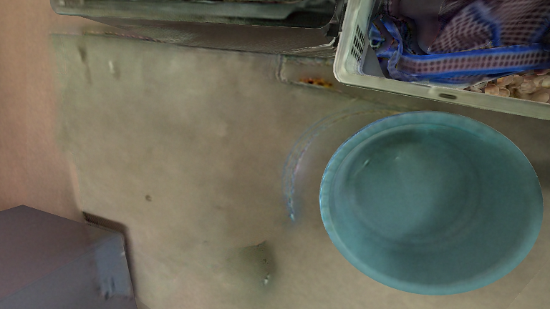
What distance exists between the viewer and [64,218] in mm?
967

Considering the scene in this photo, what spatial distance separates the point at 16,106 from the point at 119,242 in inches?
26.79

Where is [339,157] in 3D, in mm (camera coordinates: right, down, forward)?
(116, 6, 443)

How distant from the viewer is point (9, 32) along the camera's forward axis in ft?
2.87

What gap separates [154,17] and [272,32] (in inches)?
6.52

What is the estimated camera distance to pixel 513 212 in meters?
0.39

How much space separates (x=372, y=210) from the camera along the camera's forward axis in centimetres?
54.3

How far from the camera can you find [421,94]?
0.33m

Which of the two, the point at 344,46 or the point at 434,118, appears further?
the point at 434,118

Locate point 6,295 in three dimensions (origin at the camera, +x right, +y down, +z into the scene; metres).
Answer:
(-0.659, 0.347, 0.599)

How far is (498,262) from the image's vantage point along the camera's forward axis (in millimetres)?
392

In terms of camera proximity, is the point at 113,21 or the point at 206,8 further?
the point at 113,21

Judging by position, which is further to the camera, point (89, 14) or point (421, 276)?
point (421, 276)

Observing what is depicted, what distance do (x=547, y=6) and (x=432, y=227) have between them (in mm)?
393

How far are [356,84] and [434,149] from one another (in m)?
0.25

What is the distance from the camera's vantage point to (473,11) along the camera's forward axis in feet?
1.03

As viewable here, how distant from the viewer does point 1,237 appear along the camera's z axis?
831mm

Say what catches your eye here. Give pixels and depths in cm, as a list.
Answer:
- teal plastic basin (422, 200): 50.3 cm
- white plastic crate (352, 66): 40.5 cm
